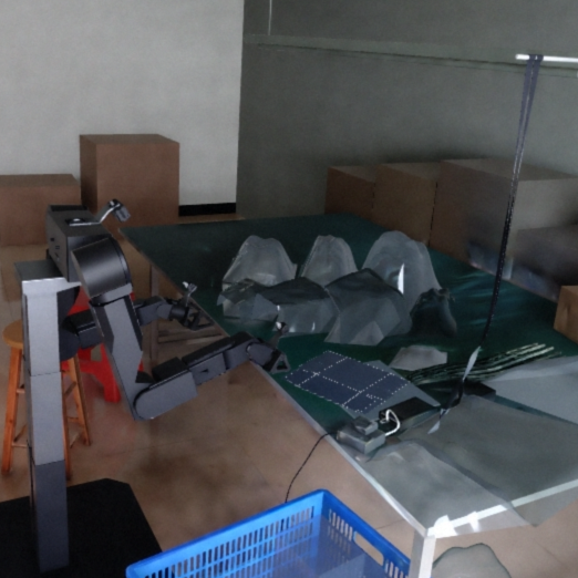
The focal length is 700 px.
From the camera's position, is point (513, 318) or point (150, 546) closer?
point (150, 546)

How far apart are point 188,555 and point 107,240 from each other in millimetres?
900

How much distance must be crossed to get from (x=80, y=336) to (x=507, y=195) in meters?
2.028

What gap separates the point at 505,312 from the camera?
9.096 feet

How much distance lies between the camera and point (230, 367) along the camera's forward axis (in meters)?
1.890

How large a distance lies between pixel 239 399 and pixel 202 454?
0.517 meters

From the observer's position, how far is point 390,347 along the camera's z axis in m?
2.389

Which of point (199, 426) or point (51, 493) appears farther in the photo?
point (199, 426)

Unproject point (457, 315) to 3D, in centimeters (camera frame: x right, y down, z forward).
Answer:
(65.5, 10.1, 271.6)

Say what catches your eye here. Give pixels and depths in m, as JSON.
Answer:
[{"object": "blue plastic crate", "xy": [328, 503], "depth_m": 2.163}, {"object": "grey plastic sheet", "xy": [455, 498], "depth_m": 1.526}, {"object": "flat panel", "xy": [374, 383], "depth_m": 2.098}]

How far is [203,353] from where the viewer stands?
1845mm

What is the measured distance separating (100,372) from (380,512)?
58.15 inches

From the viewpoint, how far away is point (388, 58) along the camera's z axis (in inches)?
100.95

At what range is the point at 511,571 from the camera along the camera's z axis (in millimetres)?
2476

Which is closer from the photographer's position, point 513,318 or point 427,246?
point 513,318

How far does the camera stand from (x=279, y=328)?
1.968m

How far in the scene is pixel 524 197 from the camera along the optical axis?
3147 mm

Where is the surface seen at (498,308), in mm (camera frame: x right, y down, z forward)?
(844, 77, 2815)
